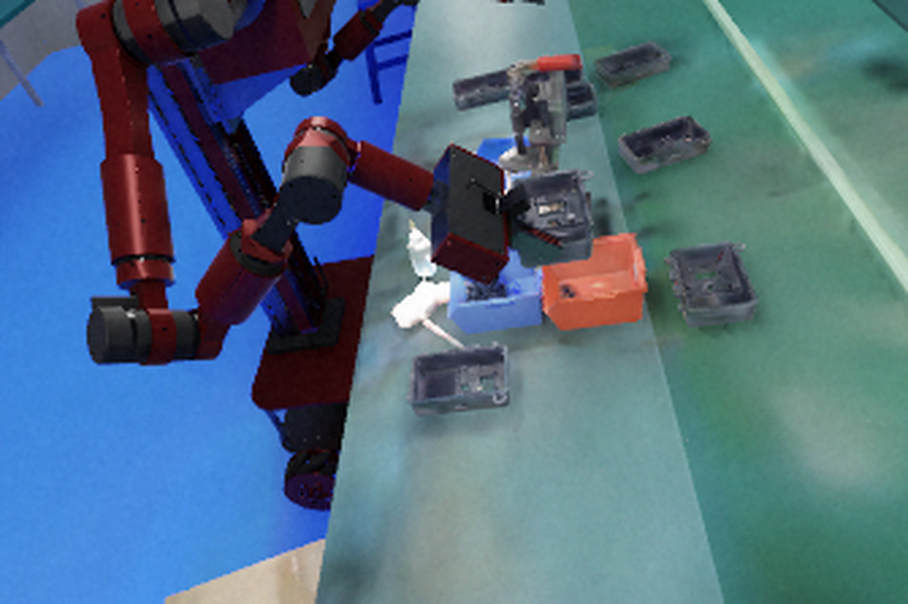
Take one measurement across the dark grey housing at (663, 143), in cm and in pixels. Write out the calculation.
Real span ≈ 15.2 cm
Endpoints: (622, 157), (706, 130)
Apparent span = √((706 - 622)² + (157 - 130)²) = 88 px
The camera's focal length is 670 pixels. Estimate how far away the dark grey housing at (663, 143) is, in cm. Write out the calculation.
Distance from the camera = focal length × real span / apparent span = 670 × 15.2 / 88 = 115.7 cm
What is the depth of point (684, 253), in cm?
99.4
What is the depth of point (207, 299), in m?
0.774
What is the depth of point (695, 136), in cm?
122.5
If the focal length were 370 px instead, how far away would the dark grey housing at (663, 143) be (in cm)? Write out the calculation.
Distance from the camera = focal length × real span / apparent span = 370 × 15.2 / 88 = 63.9 cm
